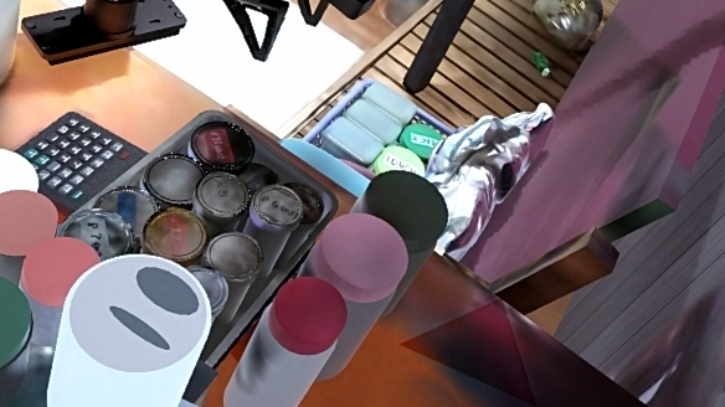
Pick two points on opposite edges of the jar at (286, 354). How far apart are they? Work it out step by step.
Physical size ≈ 7.0 cm
Edges: (252, 335), (317, 373)
Size in pixels = √((317 - 252)² + (373 - 335)²) = 75 px
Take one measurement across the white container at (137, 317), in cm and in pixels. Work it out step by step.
Physical size ≈ 9.1 cm
Edges: (59, 326), (188, 381)
Size in pixels = √((188 - 59)² + (381 - 326)²) = 140 px
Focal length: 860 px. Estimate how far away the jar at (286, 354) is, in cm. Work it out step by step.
Depth = focal length · physical size / size in pixels = 860 · 7.0 / 75 = 80.3 cm
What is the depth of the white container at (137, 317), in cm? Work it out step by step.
Depth = focal length · physical size / size in pixels = 860 · 9.1 / 140 = 55.9 cm
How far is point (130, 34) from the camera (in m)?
1.12
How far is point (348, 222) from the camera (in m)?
0.85
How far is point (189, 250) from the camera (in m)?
0.84
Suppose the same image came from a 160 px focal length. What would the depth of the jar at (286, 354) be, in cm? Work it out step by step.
Depth = focal length · physical size / size in pixels = 160 · 7.0 / 75 = 14.9 cm
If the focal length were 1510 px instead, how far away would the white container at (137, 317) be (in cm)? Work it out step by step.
Depth = focal length · physical size / size in pixels = 1510 · 9.1 / 140 = 98.2 cm
